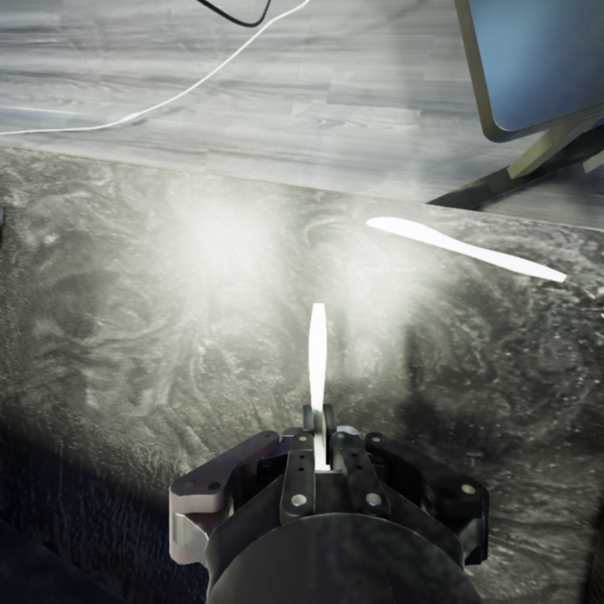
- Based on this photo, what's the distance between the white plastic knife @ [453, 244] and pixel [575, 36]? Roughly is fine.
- 25 cm
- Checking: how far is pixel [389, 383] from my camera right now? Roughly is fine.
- 29 cm
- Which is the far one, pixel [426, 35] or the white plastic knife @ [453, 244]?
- pixel [426, 35]
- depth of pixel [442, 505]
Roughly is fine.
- 11 cm
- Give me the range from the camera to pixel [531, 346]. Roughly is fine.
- 25 cm
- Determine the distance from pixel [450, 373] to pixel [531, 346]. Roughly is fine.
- 7 cm
